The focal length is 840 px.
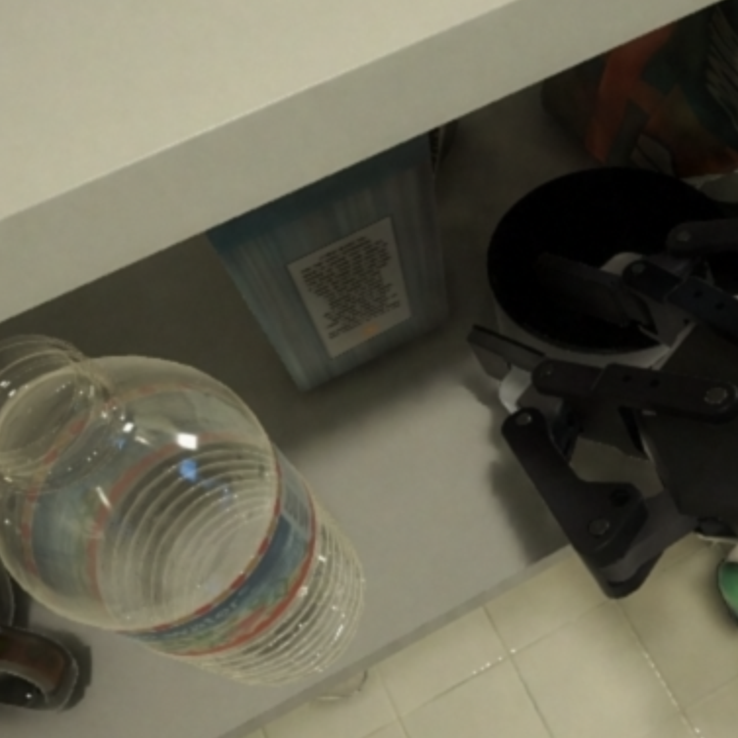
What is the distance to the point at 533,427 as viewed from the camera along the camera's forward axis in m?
0.246

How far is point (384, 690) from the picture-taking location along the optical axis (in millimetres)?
763

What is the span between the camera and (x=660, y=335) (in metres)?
0.273

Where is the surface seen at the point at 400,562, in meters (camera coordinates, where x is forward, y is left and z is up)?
(0.330, -0.014, -0.075)

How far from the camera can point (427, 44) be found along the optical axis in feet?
0.416

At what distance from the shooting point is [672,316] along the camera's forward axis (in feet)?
0.832

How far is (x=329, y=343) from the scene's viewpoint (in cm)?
34.1

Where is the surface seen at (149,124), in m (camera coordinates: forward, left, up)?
(0.127, 0.031, 0.035)

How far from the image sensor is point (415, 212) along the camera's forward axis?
28.6 centimetres

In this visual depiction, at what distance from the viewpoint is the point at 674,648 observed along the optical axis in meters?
0.728

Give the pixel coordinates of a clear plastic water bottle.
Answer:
[141,451]

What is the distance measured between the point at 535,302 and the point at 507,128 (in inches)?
4.08
